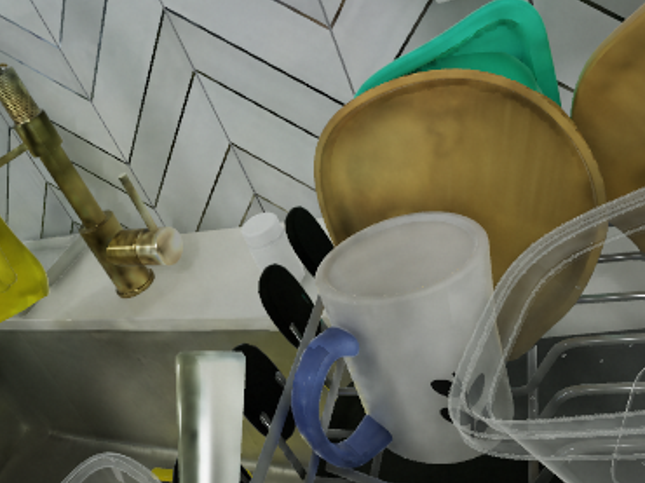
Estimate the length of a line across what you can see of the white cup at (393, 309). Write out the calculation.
Physical size ~ 11.8 cm
Edge pixels: (385, 446), (400, 216)
Apparent size = sqrt((400 - 385)**2 + (446 - 216)**2) = 230 px
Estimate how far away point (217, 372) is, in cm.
13.3
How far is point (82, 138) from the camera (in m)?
0.753
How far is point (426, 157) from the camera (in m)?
0.322
